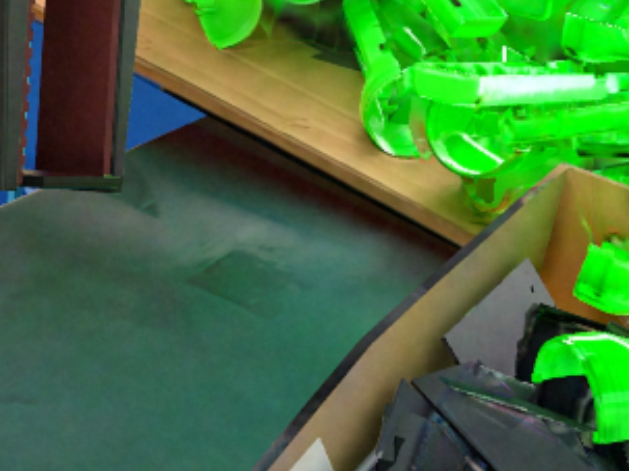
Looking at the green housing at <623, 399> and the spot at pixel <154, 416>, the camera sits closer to the green housing at <623, 399>.
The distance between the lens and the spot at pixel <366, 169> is 66 centimeters.
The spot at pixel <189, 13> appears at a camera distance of 78 centimeters.
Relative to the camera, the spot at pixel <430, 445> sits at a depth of 41 centimeters.
